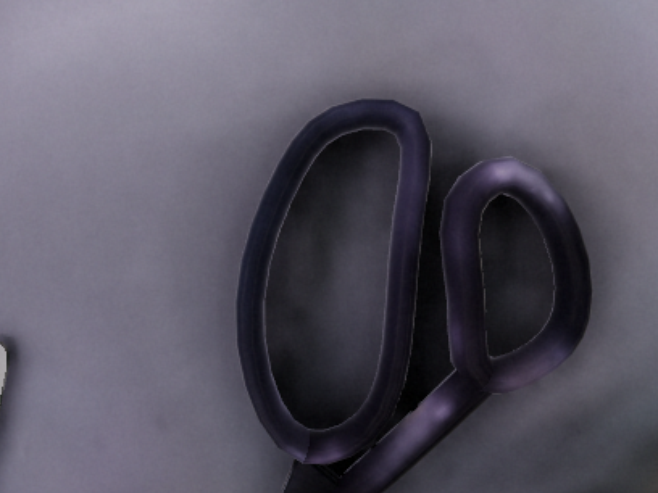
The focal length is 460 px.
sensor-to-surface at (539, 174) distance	88 millimeters
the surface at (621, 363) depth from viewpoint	104 millimeters
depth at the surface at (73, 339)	98 millimeters
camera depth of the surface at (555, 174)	101 millimeters
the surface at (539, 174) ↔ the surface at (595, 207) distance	27 millimeters
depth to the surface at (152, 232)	98 millimeters
